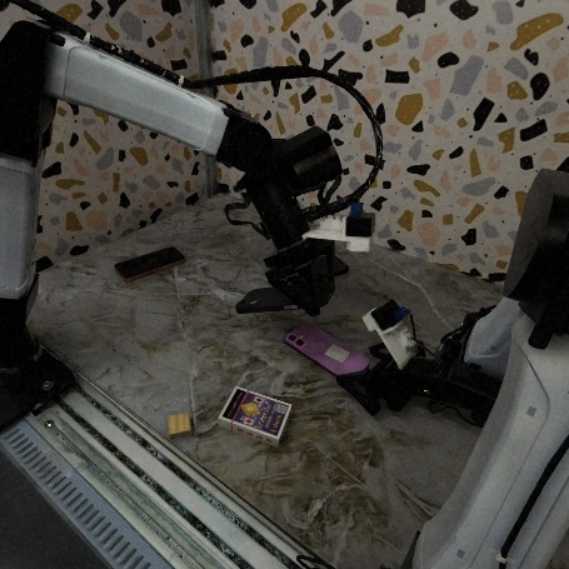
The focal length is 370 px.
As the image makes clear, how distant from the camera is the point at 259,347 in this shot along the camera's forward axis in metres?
0.65

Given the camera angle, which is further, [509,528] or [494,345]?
[494,345]

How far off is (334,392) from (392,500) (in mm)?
170

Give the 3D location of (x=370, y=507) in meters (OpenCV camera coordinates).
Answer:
(0.105, 0.272, 0.448)

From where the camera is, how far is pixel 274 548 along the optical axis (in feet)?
1.35

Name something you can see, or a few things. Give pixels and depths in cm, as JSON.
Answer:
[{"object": "light wooden block", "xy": [179, 420], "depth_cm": 50.8}, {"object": "phone", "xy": [303, 335], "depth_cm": 67.5}]

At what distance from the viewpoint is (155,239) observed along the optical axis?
0.94 meters

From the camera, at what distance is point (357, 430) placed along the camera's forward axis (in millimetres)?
532

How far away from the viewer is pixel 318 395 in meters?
0.58

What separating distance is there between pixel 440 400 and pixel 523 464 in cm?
31.0

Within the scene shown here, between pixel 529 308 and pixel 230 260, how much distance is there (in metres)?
0.72

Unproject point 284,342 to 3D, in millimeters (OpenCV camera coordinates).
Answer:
(-1, 105, 665)

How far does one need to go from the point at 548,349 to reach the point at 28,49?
1.505ft

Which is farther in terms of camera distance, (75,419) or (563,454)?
(75,419)

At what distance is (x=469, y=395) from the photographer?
45.6 cm

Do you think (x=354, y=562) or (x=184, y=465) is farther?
(x=184, y=465)

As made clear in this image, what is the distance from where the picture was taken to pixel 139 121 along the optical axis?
40.1 cm

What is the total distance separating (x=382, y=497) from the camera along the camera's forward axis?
45.9 cm
